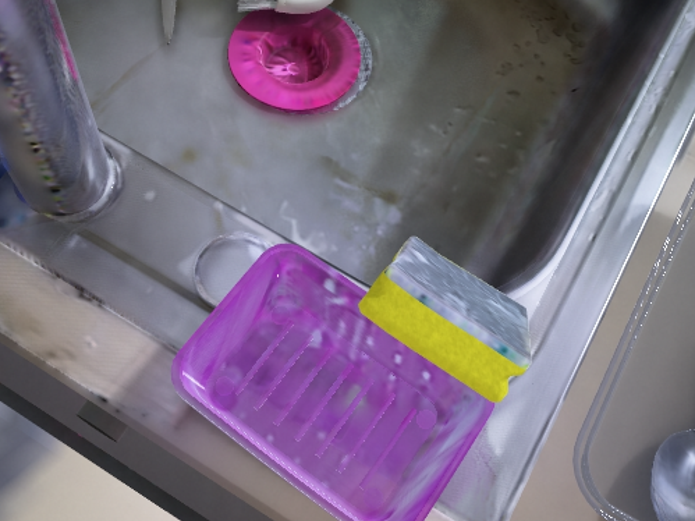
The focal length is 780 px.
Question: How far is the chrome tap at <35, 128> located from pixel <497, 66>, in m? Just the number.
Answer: 0.440

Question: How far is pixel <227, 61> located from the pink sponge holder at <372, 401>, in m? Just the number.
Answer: 0.364

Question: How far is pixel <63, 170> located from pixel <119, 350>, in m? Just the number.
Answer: 0.089

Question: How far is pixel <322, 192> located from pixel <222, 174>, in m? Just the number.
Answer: 0.078

